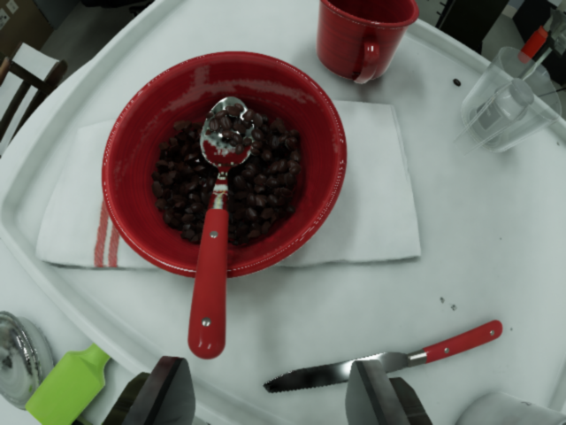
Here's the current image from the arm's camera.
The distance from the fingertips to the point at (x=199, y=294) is 6.9cm.
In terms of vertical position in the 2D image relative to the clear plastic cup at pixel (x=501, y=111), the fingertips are further down.
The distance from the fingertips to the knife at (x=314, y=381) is 14.1cm.
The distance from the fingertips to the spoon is 8.9cm.
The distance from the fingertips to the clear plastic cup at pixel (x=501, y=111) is 23.5cm.
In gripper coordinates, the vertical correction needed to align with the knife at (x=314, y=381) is 9.5cm down.
